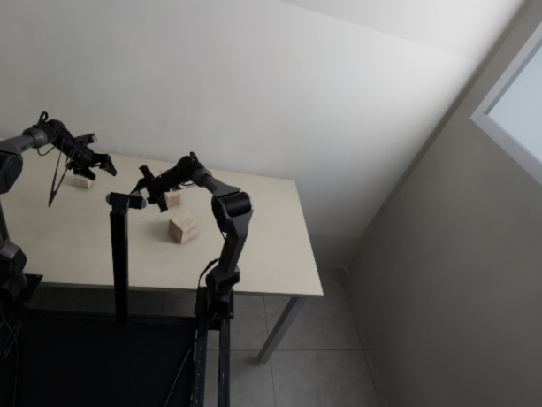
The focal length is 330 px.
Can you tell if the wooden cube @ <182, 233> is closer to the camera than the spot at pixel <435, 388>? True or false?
True

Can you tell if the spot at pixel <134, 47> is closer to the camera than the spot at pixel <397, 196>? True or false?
True

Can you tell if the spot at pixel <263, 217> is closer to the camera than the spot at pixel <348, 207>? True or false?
True

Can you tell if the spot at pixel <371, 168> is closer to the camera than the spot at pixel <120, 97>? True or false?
False

